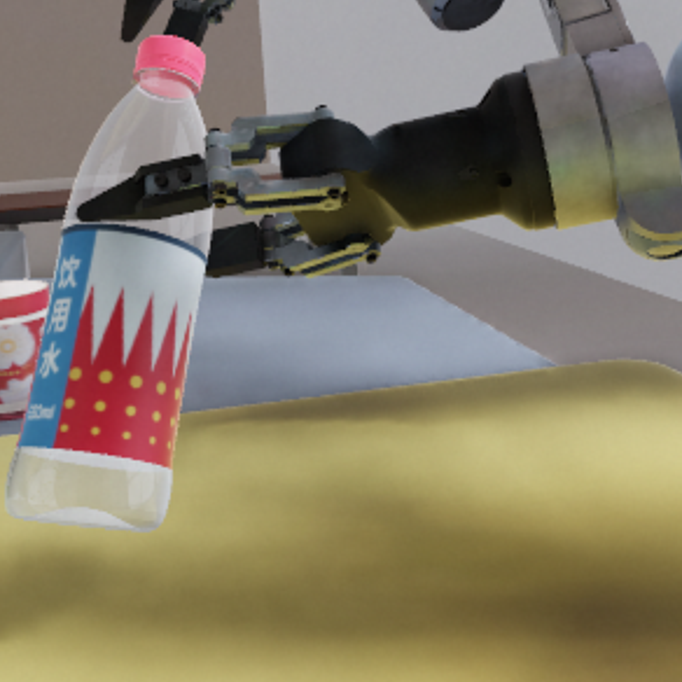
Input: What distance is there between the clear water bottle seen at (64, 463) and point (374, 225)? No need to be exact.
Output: ~17 centimetres
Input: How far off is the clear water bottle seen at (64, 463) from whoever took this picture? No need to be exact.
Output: ~41 centimetres
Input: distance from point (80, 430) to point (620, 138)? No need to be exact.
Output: ~24 centimetres
